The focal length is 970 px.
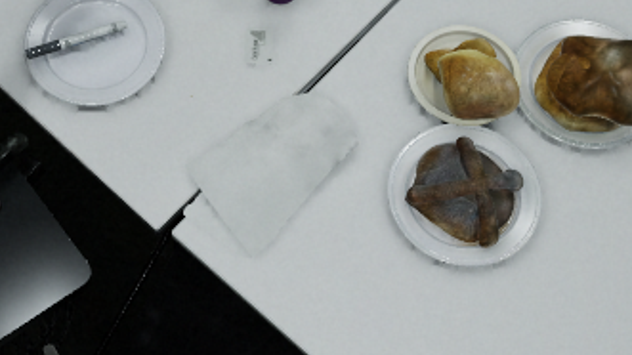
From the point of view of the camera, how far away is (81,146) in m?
1.211

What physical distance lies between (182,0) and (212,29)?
0.201 ft

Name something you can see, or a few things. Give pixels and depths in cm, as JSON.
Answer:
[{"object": "dark brown bread", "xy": [443, 187], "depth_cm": 118.7}, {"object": "brown pastries", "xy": [604, 86], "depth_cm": 120.6}, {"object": "white round plate", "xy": [105, 58], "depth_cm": 125.9}, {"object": "white napkin", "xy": [247, 191], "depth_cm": 119.9}]

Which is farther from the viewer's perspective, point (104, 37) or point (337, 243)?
point (104, 37)

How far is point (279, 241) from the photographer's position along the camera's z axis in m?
1.186

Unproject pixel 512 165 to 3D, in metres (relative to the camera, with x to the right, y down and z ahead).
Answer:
(0.245, -0.016, 1.242)

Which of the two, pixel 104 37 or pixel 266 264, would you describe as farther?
pixel 104 37

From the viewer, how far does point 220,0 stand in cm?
130.8

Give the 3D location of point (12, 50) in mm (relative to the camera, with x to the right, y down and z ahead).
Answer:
(-404, -169, 1254)

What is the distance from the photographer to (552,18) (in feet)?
4.391

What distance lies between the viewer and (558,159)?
1.260 m

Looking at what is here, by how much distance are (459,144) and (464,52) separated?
116 mm

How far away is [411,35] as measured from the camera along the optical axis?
51.61 inches

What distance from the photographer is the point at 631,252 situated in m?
1.220

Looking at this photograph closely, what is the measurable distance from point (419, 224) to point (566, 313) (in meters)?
0.201

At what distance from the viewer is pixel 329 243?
3.908 ft

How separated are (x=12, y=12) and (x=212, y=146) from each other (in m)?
0.338
